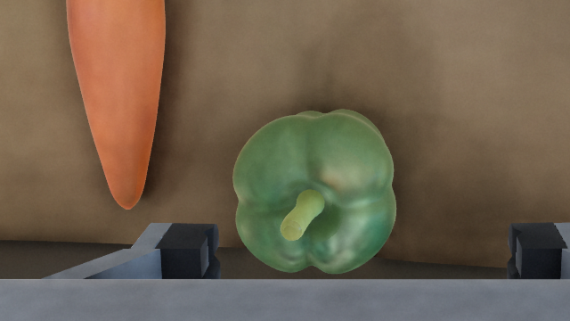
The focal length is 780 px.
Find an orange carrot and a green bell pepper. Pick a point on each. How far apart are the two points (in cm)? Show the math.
Orange carrot: pixel (121, 56), depth ≈ 23.7 cm
Green bell pepper: pixel (325, 224), depth ≈ 22.0 cm
Gap in the image plane ≈ 8.0 cm
Depth gap = 23.7 - 22.0 = 1.7 cm
Straight-line distance = sqrt(gap in the image plane^2 + depth gap^2) = sqrt(8.0^2 + 1.7^2) = 8.2 cm
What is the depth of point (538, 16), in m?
0.252
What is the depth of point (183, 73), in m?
0.268
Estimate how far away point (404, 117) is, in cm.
26.4
